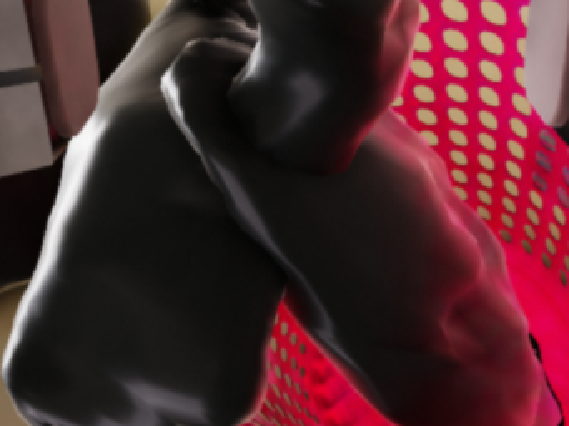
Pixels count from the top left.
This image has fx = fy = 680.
Seen from the camera, the surface at column 524, row 395 lies at a depth of 302 mm.
The range from the camera to the surface at column 100, row 223 is 216 mm.
The direct distance between the surface at column 524, row 395 and the surface at column 393, row 292 works out to 117 mm.
Taking depth into account, the surface at column 100, row 223 and the surface at column 168, row 303 are 34 mm apart.
From the lens, the surface at column 401, row 237 is about 231 mm away.
